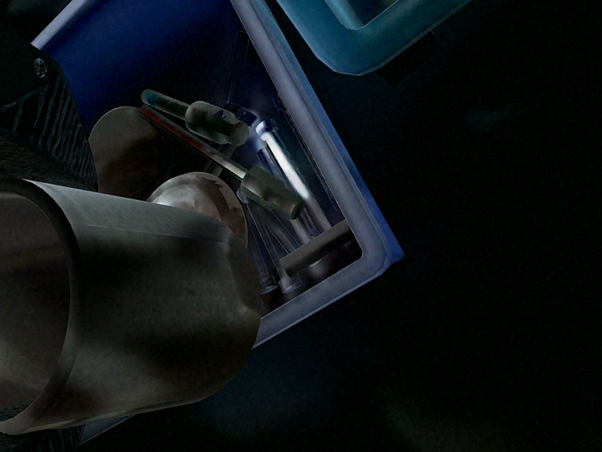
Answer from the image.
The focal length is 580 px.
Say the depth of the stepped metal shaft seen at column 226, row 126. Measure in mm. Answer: 292 mm
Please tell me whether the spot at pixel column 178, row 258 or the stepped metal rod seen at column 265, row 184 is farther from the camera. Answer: the stepped metal rod seen at column 265, row 184
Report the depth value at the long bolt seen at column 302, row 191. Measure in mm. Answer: 293 mm
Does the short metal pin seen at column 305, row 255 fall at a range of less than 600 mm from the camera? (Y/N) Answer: Y
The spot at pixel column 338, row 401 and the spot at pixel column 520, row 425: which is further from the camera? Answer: the spot at pixel column 338, row 401
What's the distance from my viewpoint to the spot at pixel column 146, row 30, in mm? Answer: 327 mm
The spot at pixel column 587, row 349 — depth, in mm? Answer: 233 mm
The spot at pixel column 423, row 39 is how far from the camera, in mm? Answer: 263 mm
